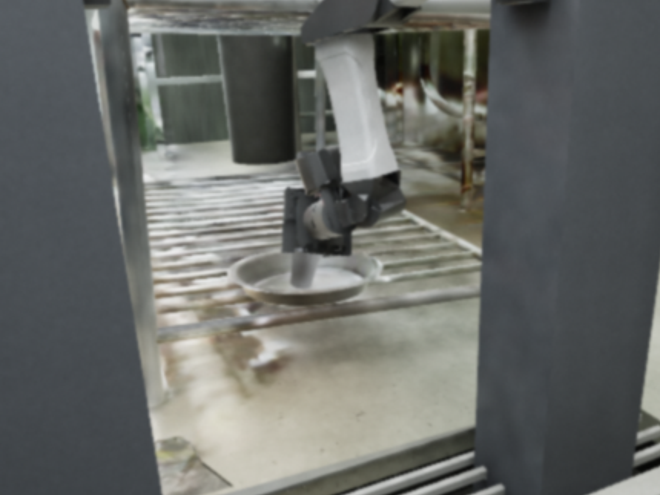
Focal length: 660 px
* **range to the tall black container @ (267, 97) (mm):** 2884
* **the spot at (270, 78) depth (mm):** 2866
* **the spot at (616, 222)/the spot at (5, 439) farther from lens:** spot at (616, 222)
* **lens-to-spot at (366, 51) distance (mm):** 845
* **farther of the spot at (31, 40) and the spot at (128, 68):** spot at (128, 68)
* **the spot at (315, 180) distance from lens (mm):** 911
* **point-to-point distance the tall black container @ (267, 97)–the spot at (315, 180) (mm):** 2065
